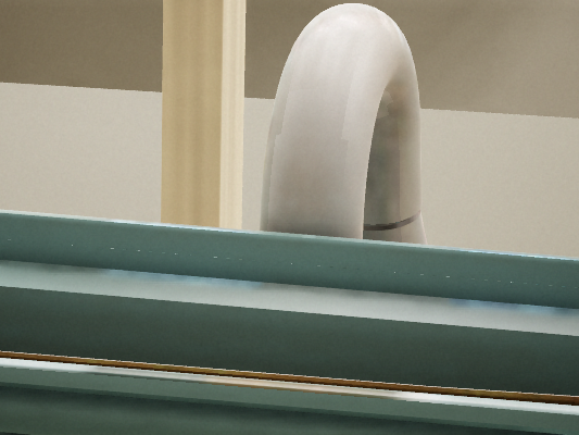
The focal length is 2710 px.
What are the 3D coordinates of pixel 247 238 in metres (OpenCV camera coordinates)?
(-0.008, 0.004, 0.515)

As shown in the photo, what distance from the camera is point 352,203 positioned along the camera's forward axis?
1.706 feet

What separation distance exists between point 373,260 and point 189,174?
0.463 m

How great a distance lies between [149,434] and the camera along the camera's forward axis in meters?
0.432

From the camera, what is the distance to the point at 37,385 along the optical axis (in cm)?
43.1

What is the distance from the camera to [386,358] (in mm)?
505

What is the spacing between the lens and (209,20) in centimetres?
95.6

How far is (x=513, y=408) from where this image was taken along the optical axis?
41.4 cm

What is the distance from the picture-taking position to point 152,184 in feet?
4.729

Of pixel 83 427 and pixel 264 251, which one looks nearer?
pixel 83 427

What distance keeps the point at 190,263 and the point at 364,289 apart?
3.4 centimetres

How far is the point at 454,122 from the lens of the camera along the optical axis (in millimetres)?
1625

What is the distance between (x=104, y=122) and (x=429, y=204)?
0.270m

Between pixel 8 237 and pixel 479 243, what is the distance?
32.21 inches

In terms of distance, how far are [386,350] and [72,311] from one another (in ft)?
0.200

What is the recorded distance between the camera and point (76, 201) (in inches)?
55.02

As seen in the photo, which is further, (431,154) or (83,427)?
(431,154)

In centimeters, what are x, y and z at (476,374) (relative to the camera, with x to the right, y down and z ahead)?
(3.5, 2.9, 50.2)

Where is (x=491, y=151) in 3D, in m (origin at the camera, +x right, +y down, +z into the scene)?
(0.115, -0.037, 1.544)

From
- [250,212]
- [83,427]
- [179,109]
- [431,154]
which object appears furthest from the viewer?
[431,154]

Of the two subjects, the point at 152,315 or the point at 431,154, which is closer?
the point at 152,315

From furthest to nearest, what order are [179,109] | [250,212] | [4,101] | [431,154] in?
[4,101] > [431,154] > [250,212] > [179,109]

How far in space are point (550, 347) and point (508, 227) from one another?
0.866m
